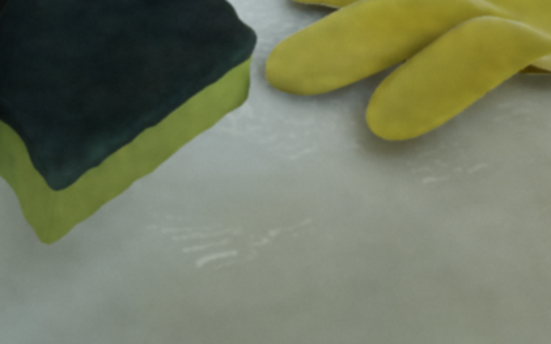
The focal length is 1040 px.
Q: Is the surface at column 28, row 58 nearer than 10 centimetres to the camera or not?
(A) Yes (B) No
A: (B)
Q: Is the surface at column 159, row 60 nearer than 50 centimetres to the camera or not?
(A) No (B) Yes
A: (B)
Q: Is the surface at column 77, row 38 nearer than 10 centimetres to the camera or not?
(A) No (B) Yes
A: (A)
